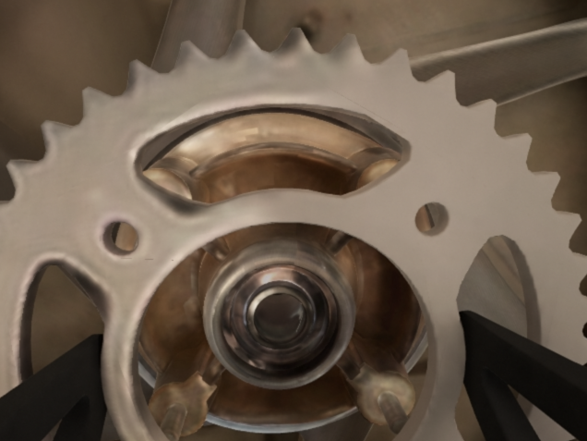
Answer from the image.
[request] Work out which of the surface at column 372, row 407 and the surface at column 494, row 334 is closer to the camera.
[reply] the surface at column 494, row 334
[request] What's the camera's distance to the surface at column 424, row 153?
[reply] 9.3cm
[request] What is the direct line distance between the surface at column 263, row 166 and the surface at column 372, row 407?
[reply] 9.6cm
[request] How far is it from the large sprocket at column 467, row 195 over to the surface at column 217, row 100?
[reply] 6.4cm
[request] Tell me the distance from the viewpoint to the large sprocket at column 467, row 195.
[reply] 9.6cm
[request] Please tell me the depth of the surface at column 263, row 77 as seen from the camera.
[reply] 8.7cm
